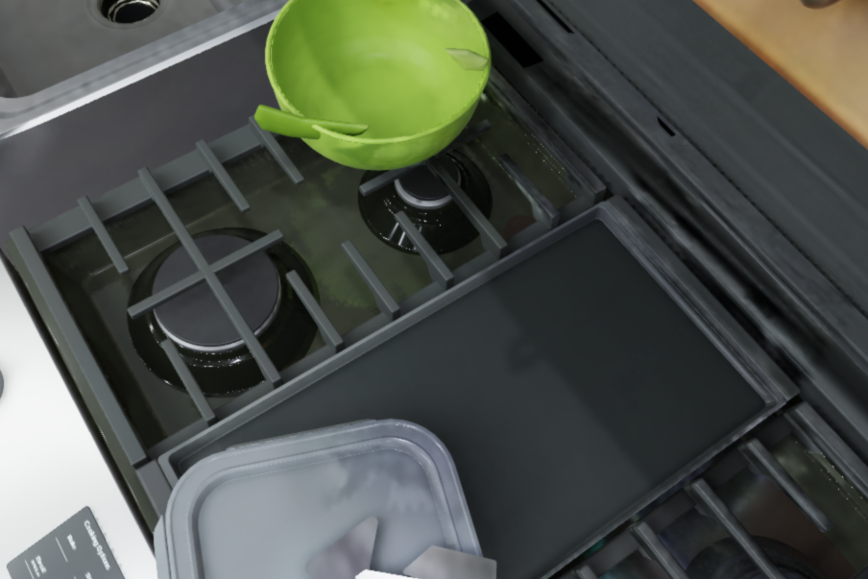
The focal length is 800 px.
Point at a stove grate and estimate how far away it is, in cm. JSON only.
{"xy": [706, 498], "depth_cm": 60.4}
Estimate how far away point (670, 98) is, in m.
0.736
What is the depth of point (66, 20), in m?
1.135
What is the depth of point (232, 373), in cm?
70.2
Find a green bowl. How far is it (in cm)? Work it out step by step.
Position in the image: (393, 60)
Endpoints: (273, 22), (474, 111)
Apparent span = √((474 - 273)² + (111 - 22)²) = 220 px
Actual span ≈ 19.8 cm
Distance = focal length × actual span / apparent span = 800 × 19.8 / 220 = 72.0 cm
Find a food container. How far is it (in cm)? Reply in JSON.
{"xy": [350, 557], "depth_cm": 52.1}
